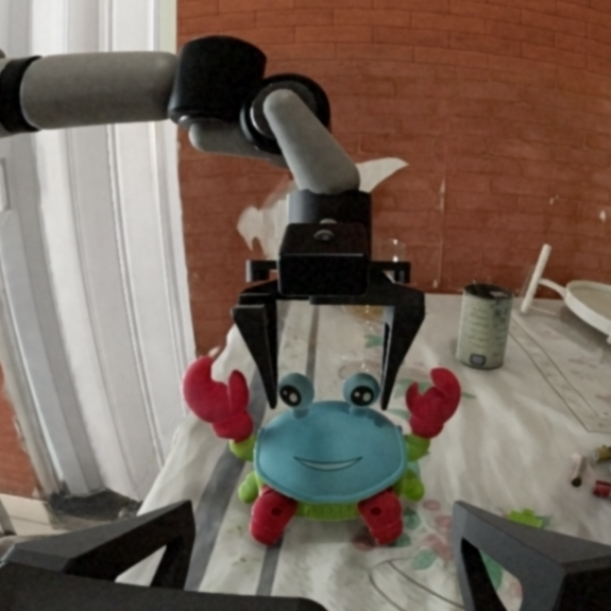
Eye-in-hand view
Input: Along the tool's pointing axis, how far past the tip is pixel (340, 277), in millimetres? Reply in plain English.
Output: About 81 mm, forward only.
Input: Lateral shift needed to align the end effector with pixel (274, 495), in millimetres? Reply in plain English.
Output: Approximately 38 mm left.
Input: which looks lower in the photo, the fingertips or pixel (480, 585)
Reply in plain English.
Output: Pixel (480, 585) is lower in the photo.
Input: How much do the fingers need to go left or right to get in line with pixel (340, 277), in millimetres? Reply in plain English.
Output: 7 mm right to line up with pixel (340, 277).
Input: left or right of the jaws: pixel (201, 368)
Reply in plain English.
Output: Hmm, left.
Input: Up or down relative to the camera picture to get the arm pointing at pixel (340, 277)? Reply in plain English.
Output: It's up.
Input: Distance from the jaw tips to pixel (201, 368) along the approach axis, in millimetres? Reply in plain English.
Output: I'd say 166 mm.
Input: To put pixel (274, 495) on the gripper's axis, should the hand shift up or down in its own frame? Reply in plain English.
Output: Shift down.
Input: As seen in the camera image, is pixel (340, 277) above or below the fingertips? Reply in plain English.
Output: In the camera image, pixel (340, 277) is above the fingertips.
